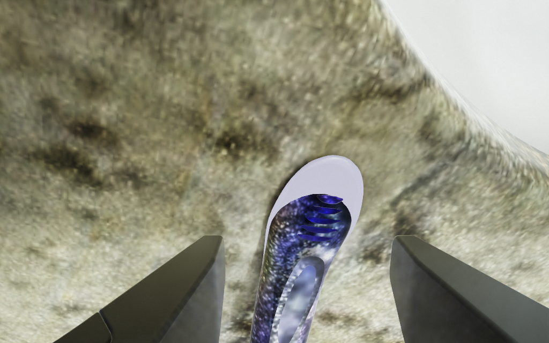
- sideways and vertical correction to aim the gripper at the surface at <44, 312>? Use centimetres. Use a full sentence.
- Lining up the fingers on the surface at <44, 312> means moving them 7.0 centimetres to the left and 3.0 centimetres down.
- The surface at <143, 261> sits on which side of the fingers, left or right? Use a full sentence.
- For alignment with the surface at <143, 261>, the direction of travel is left.
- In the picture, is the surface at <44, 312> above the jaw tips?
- No.
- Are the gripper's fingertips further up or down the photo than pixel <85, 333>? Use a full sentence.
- The gripper's fingertips are further up in the photo.
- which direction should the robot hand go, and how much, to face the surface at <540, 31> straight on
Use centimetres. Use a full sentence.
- Before approaching the surface at <540, 31>, the arm must first move 8.5 centimetres to the right and 4.0 centimetres up.
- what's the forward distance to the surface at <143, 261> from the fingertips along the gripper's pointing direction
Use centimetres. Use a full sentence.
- The surface at <143, 261> lies ahead of the gripper tips, along the gripper axis, by 1.3 centimetres.
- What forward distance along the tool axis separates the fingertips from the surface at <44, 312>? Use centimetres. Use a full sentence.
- Moving straight along its axis, the tool tip reaches the level of the surface at <44, 312> after 2.0 centimetres.
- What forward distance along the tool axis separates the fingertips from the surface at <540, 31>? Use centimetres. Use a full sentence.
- Along the gripper's pointing direction, the surface at <540, 31> lies ahead of the fingertips by 8.2 centimetres.
